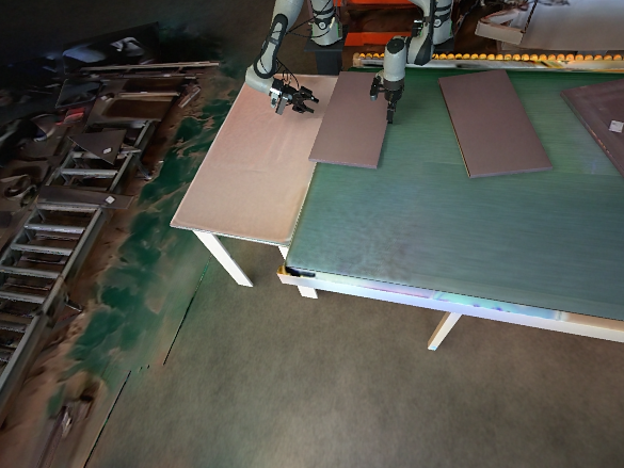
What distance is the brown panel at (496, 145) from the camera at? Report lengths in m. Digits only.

1.42

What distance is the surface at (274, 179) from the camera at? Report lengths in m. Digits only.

1.59

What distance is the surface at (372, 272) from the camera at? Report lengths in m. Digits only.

1.25

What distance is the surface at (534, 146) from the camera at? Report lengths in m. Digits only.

1.39

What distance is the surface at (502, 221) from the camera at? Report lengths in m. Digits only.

1.27

